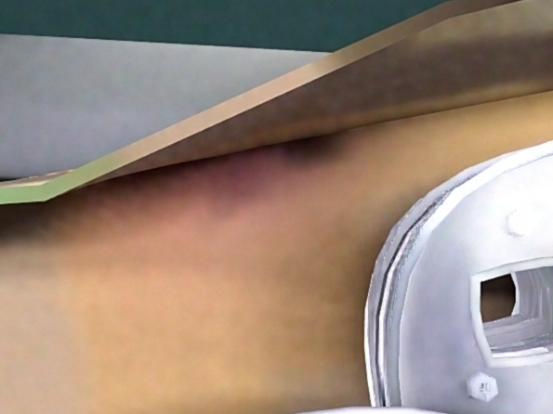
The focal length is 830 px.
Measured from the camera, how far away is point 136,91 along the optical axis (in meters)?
0.213

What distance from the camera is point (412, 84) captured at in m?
0.175

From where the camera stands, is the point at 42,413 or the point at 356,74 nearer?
the point at 356,74

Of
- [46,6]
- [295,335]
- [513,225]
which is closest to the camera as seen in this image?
[513,225]

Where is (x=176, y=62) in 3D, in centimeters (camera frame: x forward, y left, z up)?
(21.3, 2.6, 3.7)

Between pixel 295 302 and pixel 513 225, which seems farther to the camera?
pixel 295 302

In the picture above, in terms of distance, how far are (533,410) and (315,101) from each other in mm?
71

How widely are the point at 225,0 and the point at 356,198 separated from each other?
77 millimetres

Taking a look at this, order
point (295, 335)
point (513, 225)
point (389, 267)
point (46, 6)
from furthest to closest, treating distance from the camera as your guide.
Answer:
point (46, 6), point (295, 335), point (389, 267), point (513, 225)

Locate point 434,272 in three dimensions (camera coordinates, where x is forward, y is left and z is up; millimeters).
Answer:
(144, -28, -12)

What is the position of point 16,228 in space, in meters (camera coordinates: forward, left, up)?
(0.208, 0.064, -0.005)

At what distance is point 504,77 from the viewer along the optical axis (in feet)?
0.609

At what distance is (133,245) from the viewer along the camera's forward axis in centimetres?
20.6

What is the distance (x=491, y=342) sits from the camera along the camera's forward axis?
17.5cm

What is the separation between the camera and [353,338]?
0.202m

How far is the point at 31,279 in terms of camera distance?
0.206 meters

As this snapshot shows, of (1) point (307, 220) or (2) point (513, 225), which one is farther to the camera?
(1) point (307, 220)

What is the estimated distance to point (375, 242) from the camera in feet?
0.670

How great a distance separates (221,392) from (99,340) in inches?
1.28

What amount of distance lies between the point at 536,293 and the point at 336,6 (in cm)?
10.6

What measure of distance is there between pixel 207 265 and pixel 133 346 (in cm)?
2.7

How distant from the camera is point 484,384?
0.140 m

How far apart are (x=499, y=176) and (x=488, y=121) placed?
0.209ft
